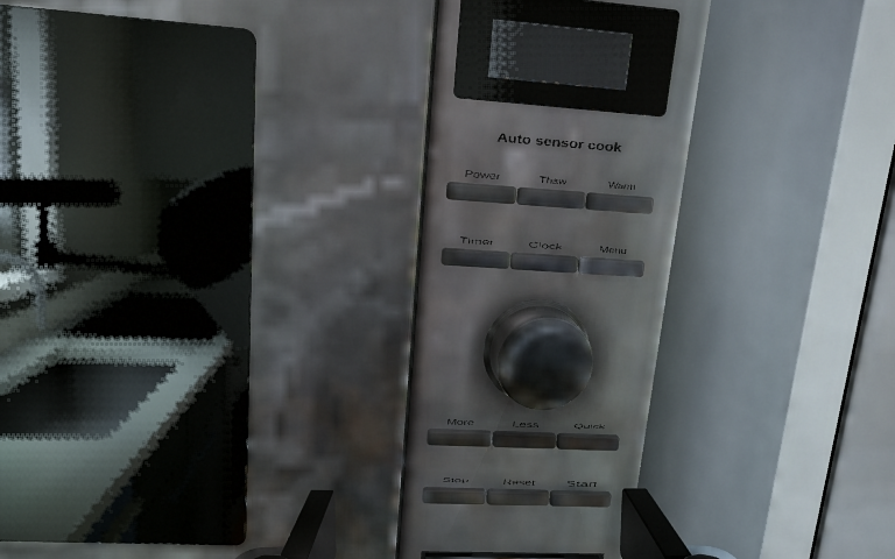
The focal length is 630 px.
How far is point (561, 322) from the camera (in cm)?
19.5
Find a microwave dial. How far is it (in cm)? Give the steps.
Position in the image: (545, 349)
Endpoints: (500, 315), (579, 394)
Size in the image = √((579 - 500)² + (394 - 315)²) = 112 px
Real size ≈ 3.5 cm
Depth = focal length × real size / size in the image = 630 × 3.5 / 112 = 19.7 cm
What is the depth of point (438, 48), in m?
0.189
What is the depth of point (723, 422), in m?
0.251
